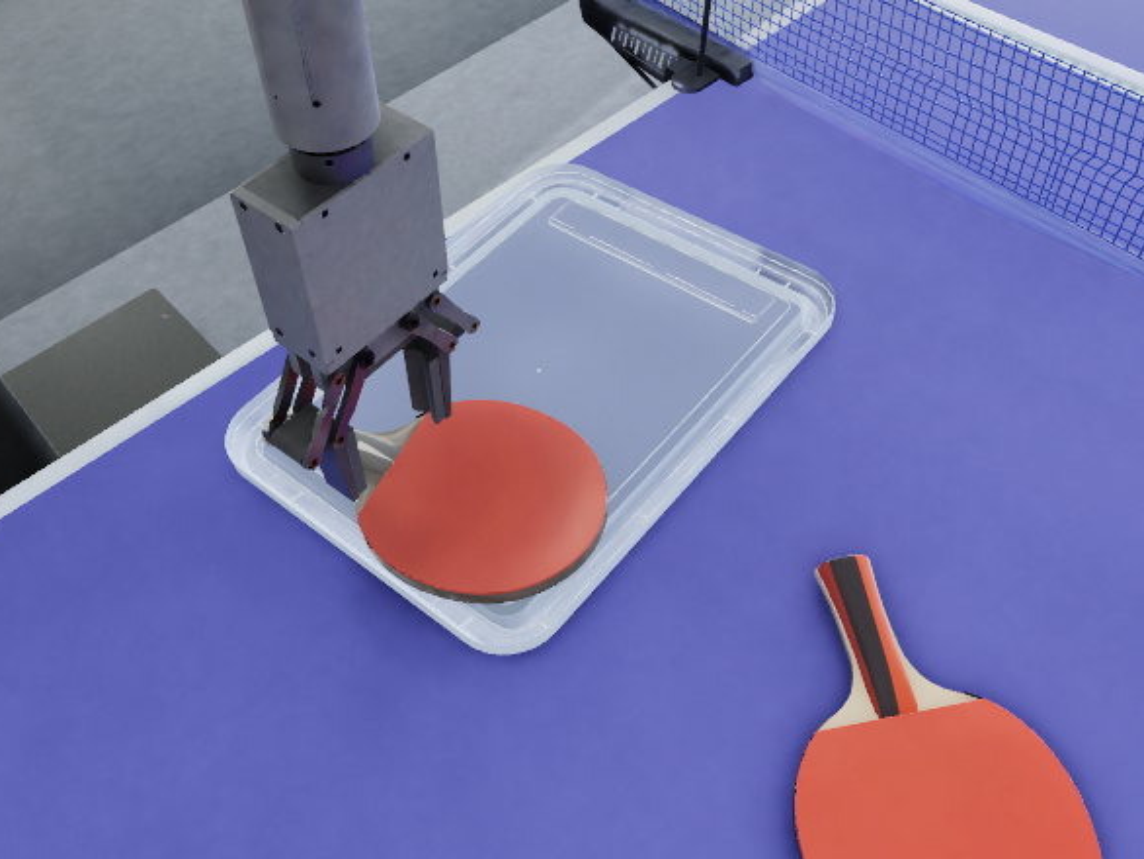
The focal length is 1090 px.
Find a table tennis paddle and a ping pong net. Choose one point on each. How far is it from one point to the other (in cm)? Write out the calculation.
Table tennis paddle: pixel (1010, 858), depth ≈ 56.4 cm
Ping pong net: pixel (694, 43), depth ≈ 102.7 cm
Gap in the image plane ≈ 61.4 cm
Depth gap = 102.7 - 56.4 = 46.3 cm
Total distance = √(gap in the image plane² + depth gap²) = √(61.4² + 46.3²) = 76.9 cm
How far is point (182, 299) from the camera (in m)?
2.01
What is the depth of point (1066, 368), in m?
0.77
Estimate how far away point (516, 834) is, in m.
0.61
